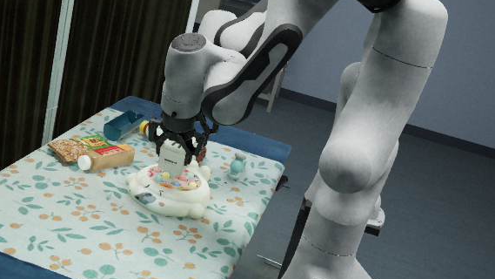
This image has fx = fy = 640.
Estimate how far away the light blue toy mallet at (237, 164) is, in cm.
182.2
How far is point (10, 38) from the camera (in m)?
2.036
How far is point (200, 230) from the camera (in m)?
1.496
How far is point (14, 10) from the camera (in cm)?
200.4
